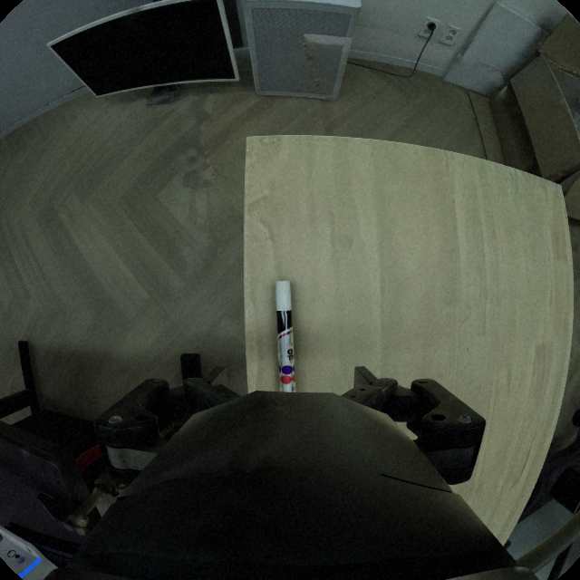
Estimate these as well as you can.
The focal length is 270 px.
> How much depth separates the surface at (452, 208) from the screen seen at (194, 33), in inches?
11
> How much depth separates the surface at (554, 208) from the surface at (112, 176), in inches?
27
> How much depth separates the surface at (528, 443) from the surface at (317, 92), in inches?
25
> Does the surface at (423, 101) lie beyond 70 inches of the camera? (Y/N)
N
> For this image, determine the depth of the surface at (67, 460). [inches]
8
